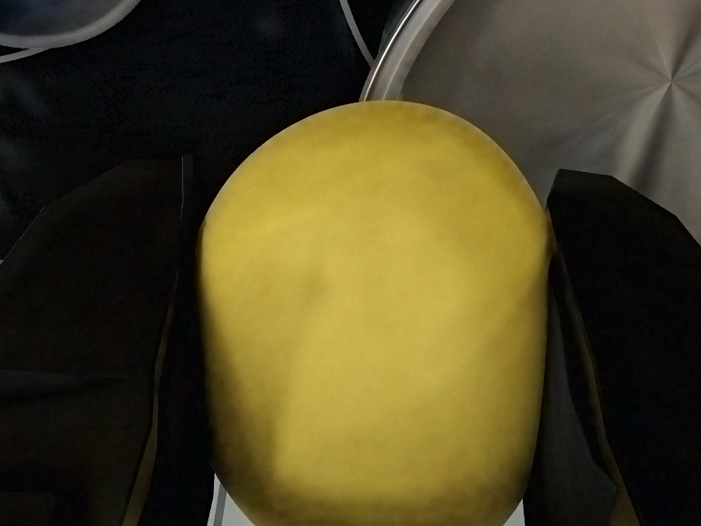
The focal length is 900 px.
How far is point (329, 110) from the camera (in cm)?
7.3
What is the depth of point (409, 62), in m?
0.10
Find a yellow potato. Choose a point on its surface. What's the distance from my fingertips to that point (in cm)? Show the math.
Where the fingertips would meet: at (371, 268), depth ~ 8.8 cm
Yellow potato: at (375, 309), depth ~ 6.2 cm
Ahead = object depth - fingertip depth = 6.2 - 8.8 = -2.6 cm
Right of the fingertips ~ 0.0 cm
Down from the fingertips ~ 0.2 cm
Distance = sqrt(ahead**2 + right**2 + down**2) = sqrt((-2.6)**2 + 0.0**2 + 0.2**2) = 2.6 cm
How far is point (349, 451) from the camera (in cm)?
6.5
